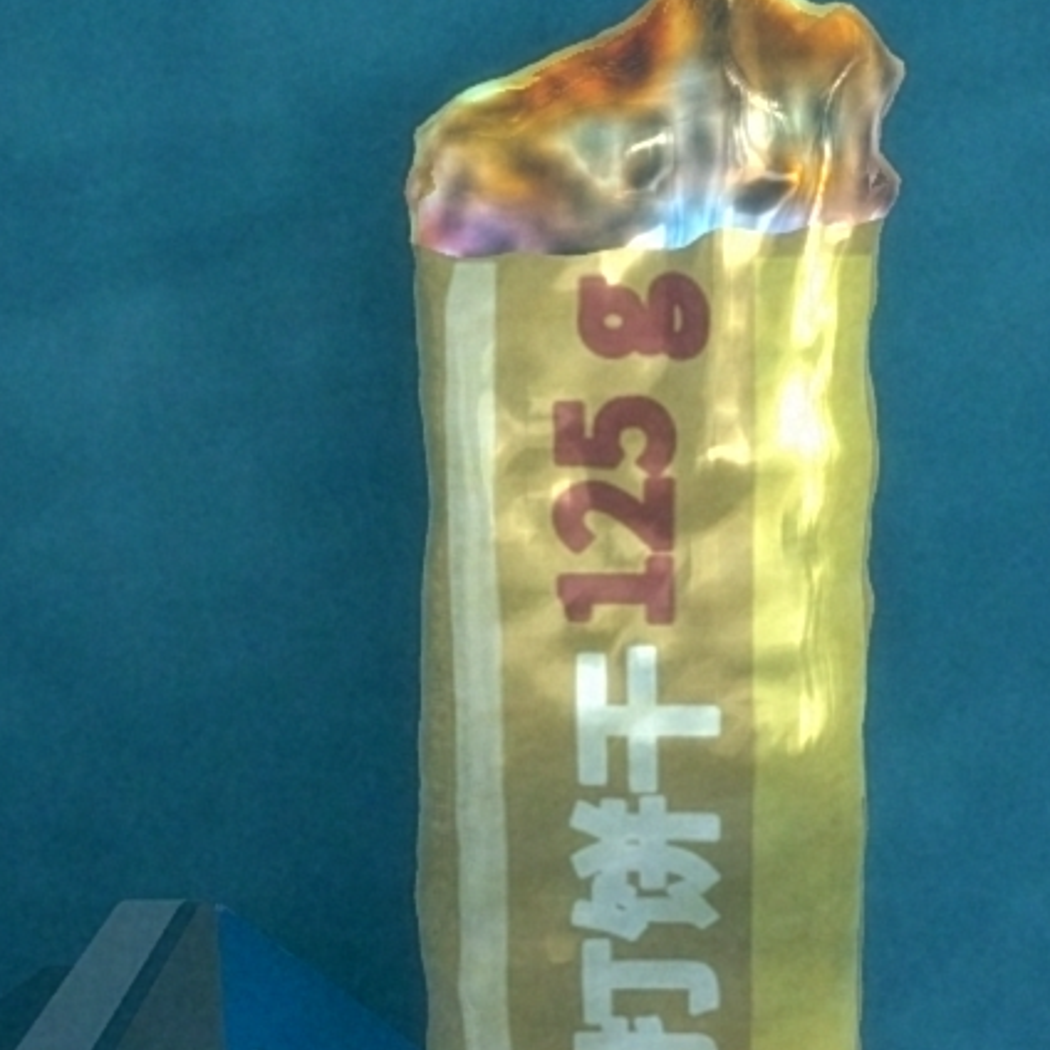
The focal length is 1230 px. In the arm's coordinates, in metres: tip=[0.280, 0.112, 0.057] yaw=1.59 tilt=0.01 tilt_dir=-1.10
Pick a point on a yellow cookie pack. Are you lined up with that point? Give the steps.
Yellow cookie pack: pixel (650, 612)
Spot straight below the gripper: (640, 883)
Gap right in the picture ~ 0.001 m
Gap up in the picture ~ 0.028 m
Picture right, in the arm's axes = (cos(yaw), sin(yaw)) = (cos(1.59), sin(1.59)) = (-0.019, 1.000)
Picture up, in the arm's axes = (-sin(yaw), cos(yaw)) = (-1.000, -0.019)
Move = gap right * picture right + gap up * picture up = 0.001 * (-0.019, 1.000) + 0.028 * (-1.000, -0.019) = (-0.028, 0.000) m
Goal = tip + move = (0.280, 0.112) + (-0.028, 0.000) = (0.252, 0.112) m
Distance to move = sqrt((-0.028)**2 + 0.000**2) = 0.028 m
Lined up (within 0.02 m)? 0.028 >= 0.02, so no
